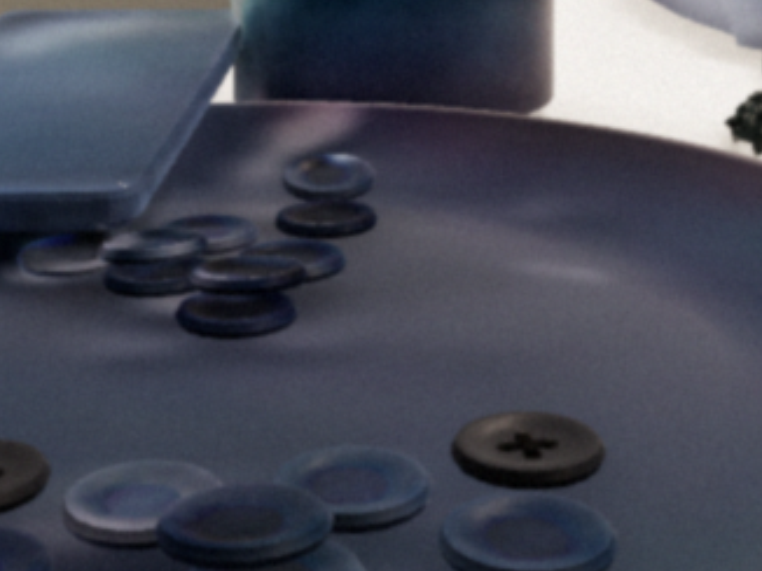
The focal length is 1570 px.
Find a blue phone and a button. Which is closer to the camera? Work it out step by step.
Blue phone: pixel (1, 141), depth ≈ 30.5 cm
Button: pixel (541, 532), depth ≈ 17.5 cm
Depths: 17.5 < 30.5
Answer: button
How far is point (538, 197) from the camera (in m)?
0.307
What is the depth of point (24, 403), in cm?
22.5
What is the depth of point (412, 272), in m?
0.274
